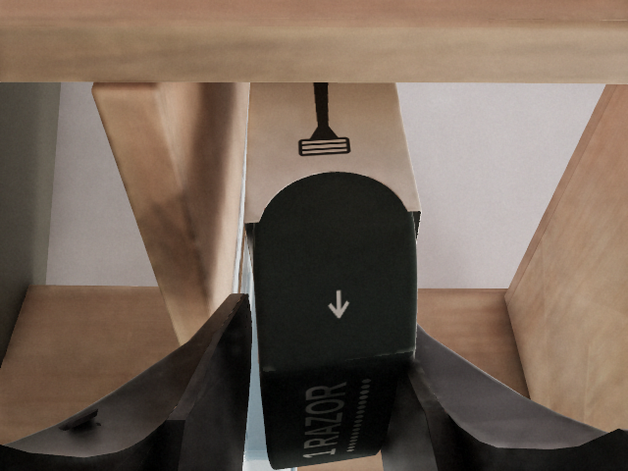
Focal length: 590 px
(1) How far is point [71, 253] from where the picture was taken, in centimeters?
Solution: Around 62.2 cm.
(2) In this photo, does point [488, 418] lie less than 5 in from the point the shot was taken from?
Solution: yes
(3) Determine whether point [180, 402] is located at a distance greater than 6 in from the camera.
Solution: no
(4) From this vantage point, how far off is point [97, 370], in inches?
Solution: I'd estimate 18.7 in.
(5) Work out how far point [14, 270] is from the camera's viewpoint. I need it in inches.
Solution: The depth is 19.7 in.
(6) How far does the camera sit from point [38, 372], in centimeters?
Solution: 47.4 cm from the camera.
